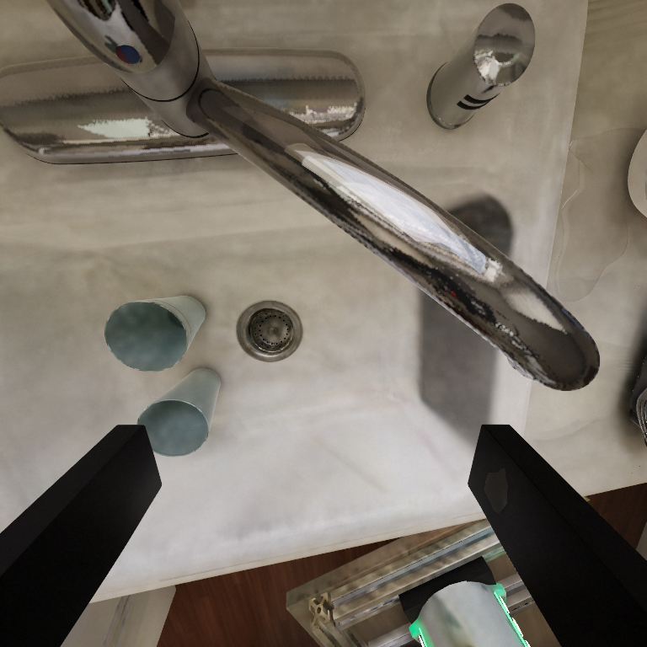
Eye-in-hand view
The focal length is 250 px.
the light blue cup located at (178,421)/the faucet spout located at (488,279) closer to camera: faucet spout
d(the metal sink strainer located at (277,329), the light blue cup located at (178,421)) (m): 0.216
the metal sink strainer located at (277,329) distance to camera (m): 0.473
